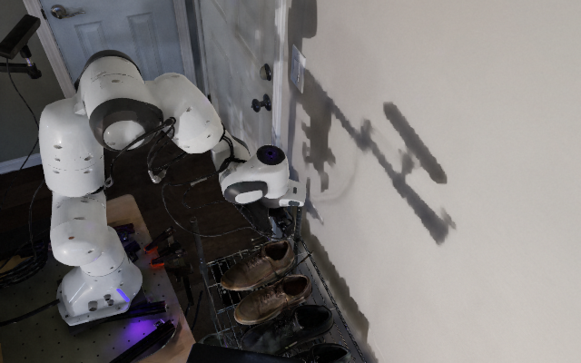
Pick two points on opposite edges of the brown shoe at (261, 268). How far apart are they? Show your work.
Real span ~ 25.9 cm
Endpoints: (230, 289), (292, 249)
Span in pixels = sqrt((292 - 230)**2 + (289 - 249)**2) = 74 px
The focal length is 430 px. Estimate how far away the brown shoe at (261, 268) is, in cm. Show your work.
Depth = focal length * real span / span in pixels = 430 * 25.9 / 74 = 150.5 cm
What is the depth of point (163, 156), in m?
2.732
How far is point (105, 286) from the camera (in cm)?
111.5
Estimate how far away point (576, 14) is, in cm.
51.4
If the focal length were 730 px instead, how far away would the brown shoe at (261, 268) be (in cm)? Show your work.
Depth = focal length * real span / span in pixels = 730 * 25.9 / 74 = 255.5 cm
